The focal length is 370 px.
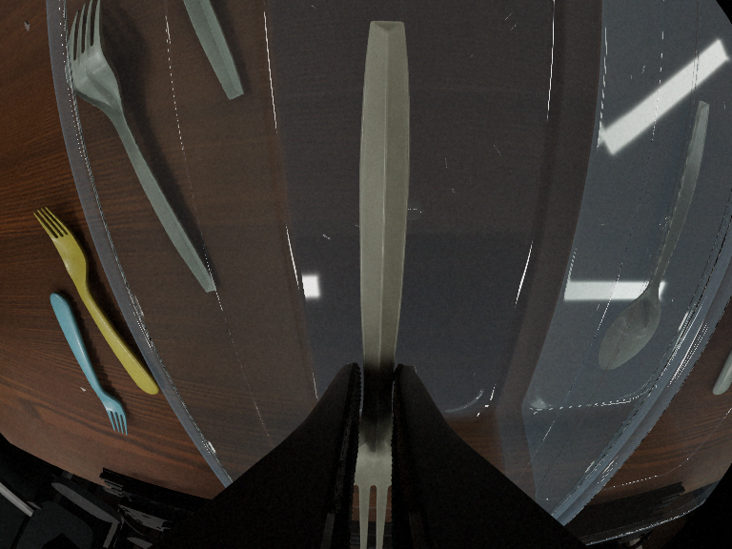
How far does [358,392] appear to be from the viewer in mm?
94

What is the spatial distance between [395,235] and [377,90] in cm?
3.2

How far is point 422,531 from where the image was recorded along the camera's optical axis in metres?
0.038

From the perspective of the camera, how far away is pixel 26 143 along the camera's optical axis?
0.146 m

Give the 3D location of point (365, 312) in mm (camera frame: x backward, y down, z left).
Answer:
(-89, 9, 0)

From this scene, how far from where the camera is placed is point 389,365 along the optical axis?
0.304 feet

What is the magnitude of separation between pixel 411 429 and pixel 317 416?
1.8cm

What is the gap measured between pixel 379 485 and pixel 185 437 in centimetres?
24.7

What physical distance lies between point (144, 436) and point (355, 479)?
294 mm

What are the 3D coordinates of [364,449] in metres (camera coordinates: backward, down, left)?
(-0.101, 0.051, 0.000)

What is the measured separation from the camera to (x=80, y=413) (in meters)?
0.299

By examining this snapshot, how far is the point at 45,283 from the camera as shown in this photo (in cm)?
20.3

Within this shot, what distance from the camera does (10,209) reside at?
0.171 metres

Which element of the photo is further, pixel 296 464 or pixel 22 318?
pixel 22 318

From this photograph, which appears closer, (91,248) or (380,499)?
(380,499)

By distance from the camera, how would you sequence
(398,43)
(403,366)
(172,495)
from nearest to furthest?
(398,43), (403,366), (172,495)

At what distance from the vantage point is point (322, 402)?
0.237 ft
